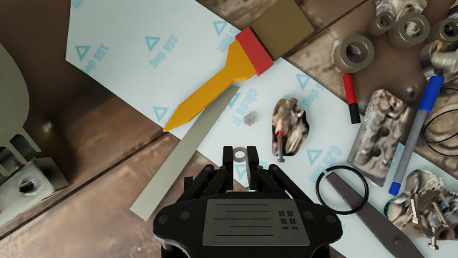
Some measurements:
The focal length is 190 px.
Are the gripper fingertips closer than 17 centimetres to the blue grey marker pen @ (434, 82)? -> nope
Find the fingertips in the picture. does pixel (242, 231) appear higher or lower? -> lower
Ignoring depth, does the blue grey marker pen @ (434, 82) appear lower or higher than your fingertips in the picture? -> higher
